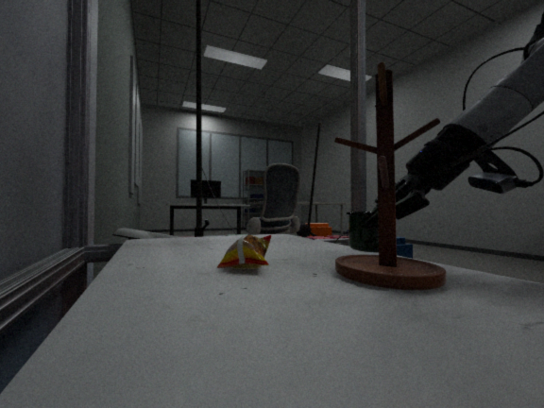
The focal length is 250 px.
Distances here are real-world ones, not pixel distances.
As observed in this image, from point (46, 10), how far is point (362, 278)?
41.65 inches

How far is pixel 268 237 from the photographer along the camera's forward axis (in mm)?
454

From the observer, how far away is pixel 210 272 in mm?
391

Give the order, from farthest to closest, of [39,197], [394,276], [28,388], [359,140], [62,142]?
[359,140], [62,142], [39,197], [394,276], [28,388]

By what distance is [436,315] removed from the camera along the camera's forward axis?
0.258 metres

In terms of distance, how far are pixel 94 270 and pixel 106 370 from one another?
146.1 centimetres

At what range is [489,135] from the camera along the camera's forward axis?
0.429 meters

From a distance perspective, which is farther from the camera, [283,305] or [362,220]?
[362,220]

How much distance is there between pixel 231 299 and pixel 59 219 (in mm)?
831

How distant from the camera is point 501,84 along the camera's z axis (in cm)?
43.3

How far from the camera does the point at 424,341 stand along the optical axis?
207 mm

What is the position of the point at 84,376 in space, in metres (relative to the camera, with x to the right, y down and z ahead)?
(-0.115, 0.105, 0.141)

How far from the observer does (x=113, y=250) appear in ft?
2.882

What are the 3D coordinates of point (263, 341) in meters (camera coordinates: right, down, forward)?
(-0.008, 0.107, 0.193)

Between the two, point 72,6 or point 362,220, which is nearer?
point 362,220

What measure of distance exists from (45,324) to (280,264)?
0.762 metres

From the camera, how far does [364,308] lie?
0.269 metres
